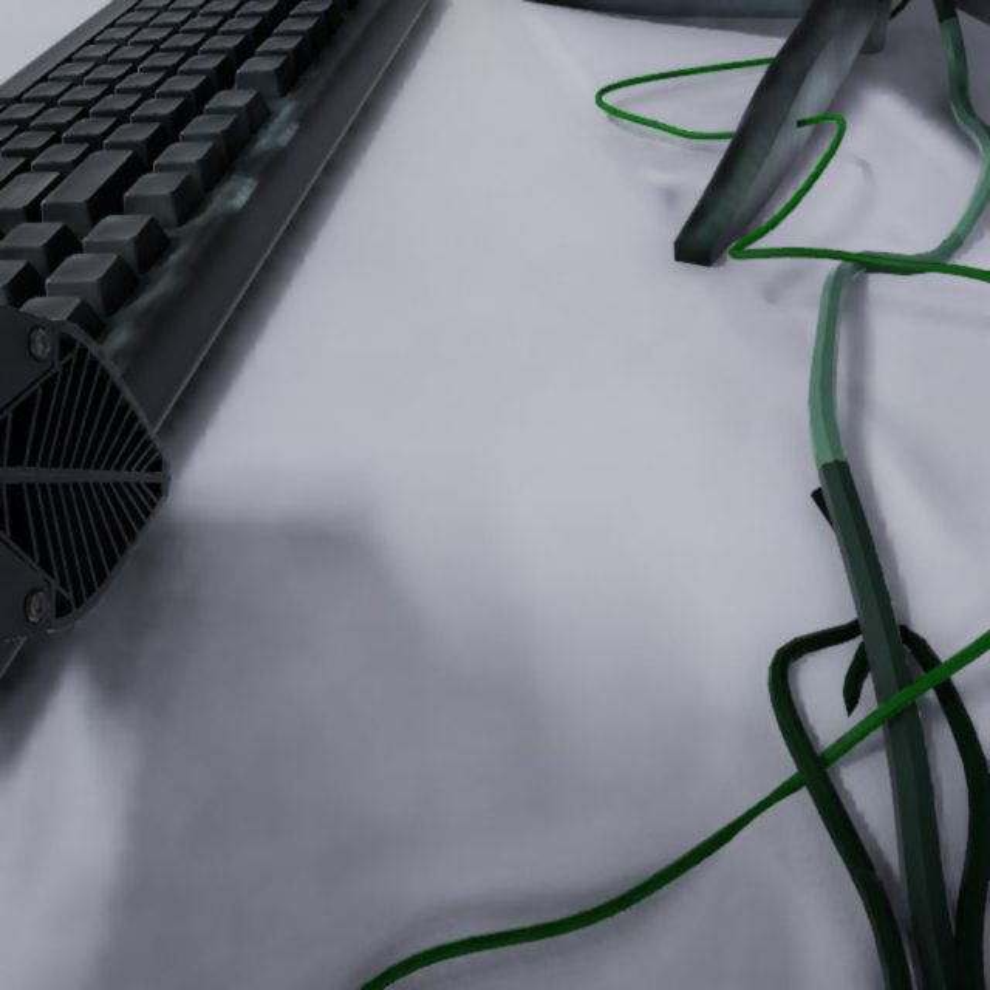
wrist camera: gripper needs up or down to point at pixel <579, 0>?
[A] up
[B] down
[A]

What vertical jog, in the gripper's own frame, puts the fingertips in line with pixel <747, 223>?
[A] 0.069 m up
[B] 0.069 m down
[A]

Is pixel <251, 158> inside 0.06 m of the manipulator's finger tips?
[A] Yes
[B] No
[B]

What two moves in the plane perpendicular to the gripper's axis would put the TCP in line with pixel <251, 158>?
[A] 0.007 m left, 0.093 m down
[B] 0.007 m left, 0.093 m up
[B]

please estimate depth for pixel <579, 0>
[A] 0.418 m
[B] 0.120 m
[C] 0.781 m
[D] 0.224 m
[A]

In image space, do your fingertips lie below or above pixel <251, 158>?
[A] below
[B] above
[A]

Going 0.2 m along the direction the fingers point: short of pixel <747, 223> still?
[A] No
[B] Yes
[A]

